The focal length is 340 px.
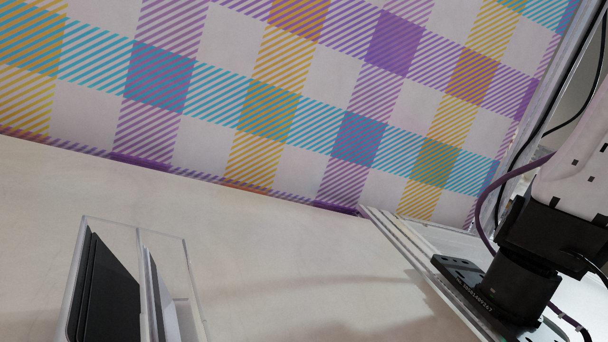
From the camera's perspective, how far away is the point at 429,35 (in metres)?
0.60

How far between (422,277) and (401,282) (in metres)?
0.07

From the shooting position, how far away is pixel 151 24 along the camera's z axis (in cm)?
49.9

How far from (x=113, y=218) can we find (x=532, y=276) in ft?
1.38

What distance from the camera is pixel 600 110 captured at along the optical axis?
0.27m

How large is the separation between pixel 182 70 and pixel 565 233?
1.709 feet

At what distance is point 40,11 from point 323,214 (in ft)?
1.60

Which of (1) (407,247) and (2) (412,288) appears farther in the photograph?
(1) (407,247)

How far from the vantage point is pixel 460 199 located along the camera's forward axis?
0.73 meters

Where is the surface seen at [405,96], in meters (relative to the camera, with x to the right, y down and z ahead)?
(0.186, -0.136, 0.627)

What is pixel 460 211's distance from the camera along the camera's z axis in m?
0.74

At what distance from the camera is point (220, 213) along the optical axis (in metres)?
0.42

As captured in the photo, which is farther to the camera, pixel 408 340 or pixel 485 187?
pixel 485 187

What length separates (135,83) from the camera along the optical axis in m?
0.52

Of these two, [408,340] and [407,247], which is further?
[407,247]

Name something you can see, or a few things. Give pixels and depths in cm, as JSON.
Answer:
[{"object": "black card", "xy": [74, 320], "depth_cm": 13.9}]

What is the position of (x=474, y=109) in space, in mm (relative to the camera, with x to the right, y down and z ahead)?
(332, -121, 669)

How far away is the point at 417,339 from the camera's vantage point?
12.24 inches
